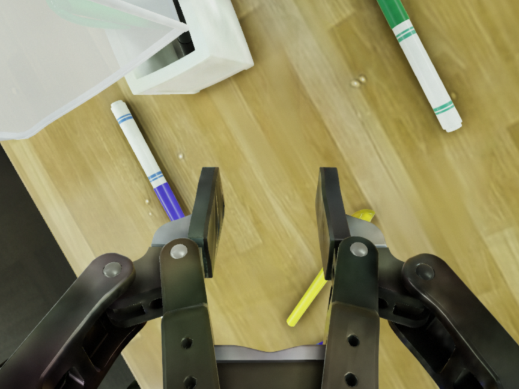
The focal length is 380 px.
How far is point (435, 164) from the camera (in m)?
0.32
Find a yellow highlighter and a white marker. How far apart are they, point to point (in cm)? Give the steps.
Yellow highlighter: at (311, 295), depth: about 35.5 cm
White marker: at (440, 96), depth: about 29.2 cm
Gap across the image: about 19.7 cm
Depth gap = 35.5 - 29.2 = 6.3 cm
Total distance = sqrt(gap across the image^2 + depth gap^2) = sqrt(19.7^2 + 6.3^2) = 20.7 cm
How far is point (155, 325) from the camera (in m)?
0.42
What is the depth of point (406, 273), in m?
0.11
